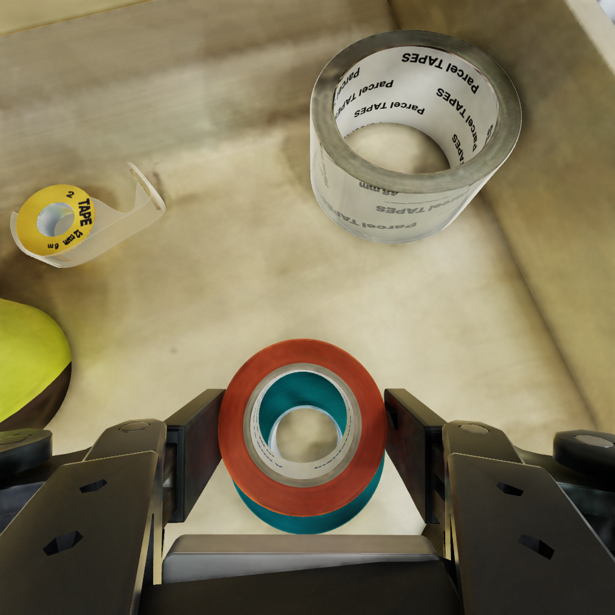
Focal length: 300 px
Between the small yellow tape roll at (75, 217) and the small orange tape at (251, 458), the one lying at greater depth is the small yellow tape roll.
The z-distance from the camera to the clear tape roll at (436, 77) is 16 centimeters.
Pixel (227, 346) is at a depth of 17 centimeters.
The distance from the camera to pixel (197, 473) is 8 centimeters.
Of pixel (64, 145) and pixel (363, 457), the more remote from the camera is pixel (64, 145).
